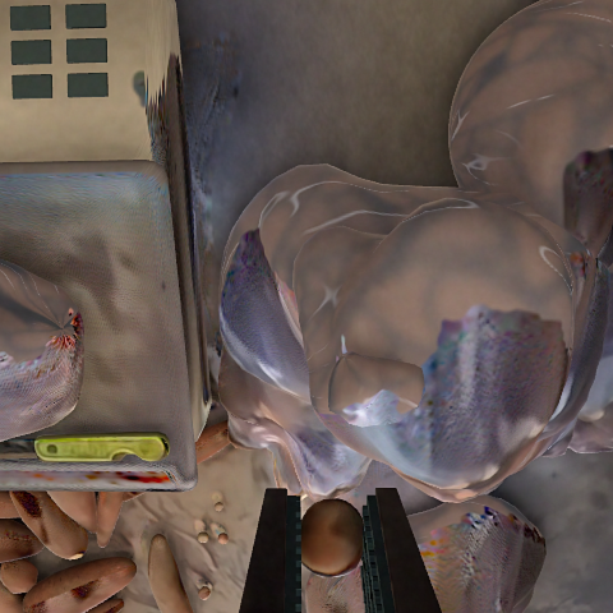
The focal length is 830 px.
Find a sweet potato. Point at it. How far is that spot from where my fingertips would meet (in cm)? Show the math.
Where the fingertips would meet: pixel (331, 542), depth ~ 18.5 cm
Sweet potato: pixel (166, 579), depth ~ 73.9 cm
Forward = object depth - fingertip depth = 73.9 - 18.5 = 55.4 cm
Right of the fingertips ~ -12.4 cm
Down from the fingertips ~ 18.9 cm
Straight-line distance = sqrt(forward**2 + right**2 + down**2) = sqrt(55.4**2 + (-12.4)**2 + 18.9**2) = 59.8 cm
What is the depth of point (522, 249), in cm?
40.9
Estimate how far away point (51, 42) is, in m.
0.53
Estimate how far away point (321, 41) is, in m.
0.56
